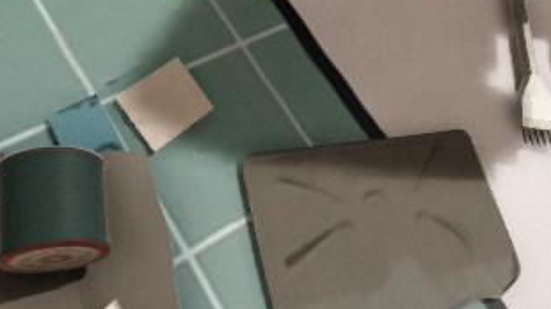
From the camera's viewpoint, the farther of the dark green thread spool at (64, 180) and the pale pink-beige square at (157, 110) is the pale pink-beige square.
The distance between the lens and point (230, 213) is 19.4 cm.
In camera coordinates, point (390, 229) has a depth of 20.5 cm.
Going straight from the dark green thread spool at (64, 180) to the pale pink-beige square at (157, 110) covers 5.2 cm.
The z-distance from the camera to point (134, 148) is 19.4 cm.
